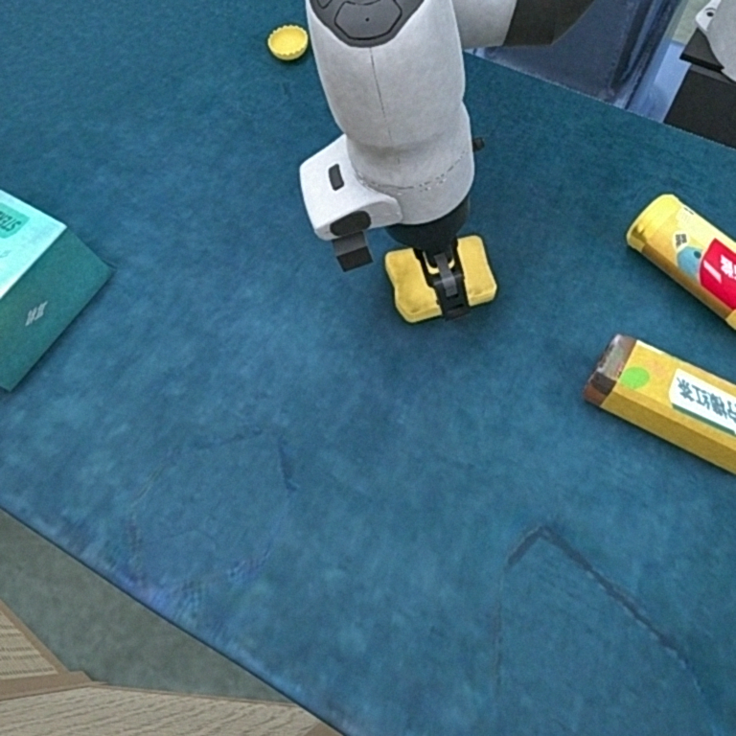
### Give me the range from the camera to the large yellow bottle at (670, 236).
609 mm

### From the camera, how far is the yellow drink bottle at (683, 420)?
541 mm

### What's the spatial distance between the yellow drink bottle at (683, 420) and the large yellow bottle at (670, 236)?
183 mm

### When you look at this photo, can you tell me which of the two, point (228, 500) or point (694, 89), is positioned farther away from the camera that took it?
point (694, 89)

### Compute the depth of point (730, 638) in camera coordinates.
522 mm

